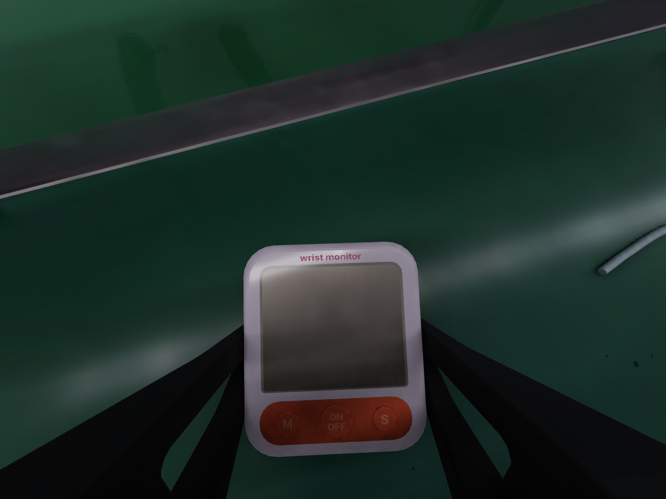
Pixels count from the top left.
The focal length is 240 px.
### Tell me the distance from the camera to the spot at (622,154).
Approx. 0.183 metres

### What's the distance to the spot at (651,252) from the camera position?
Approx. 0.167 metres

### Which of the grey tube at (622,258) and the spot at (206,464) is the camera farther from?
The grey tube at (622,258)

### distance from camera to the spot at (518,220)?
Approx. 0.172 metres

